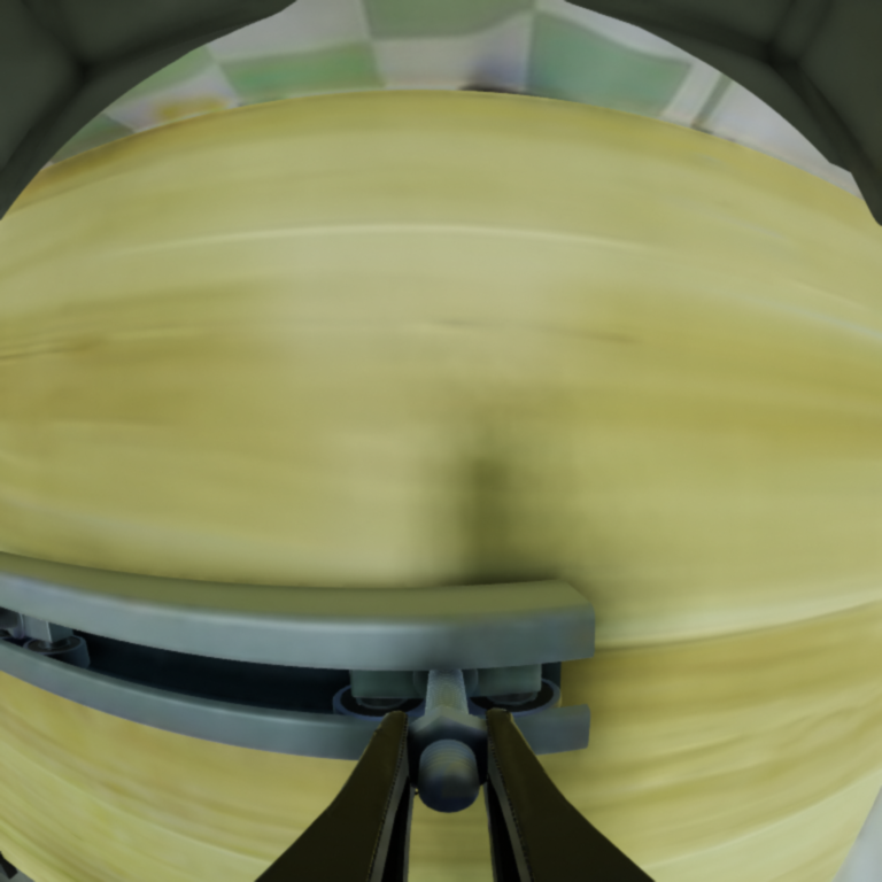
Ignoring sideways offset, the metal rail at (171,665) is ahead of the fingertips along the gripper's pointing direction by 2.5 in.
The lateral move that lines the hand up with the metal rail is 4.9 in to the left.
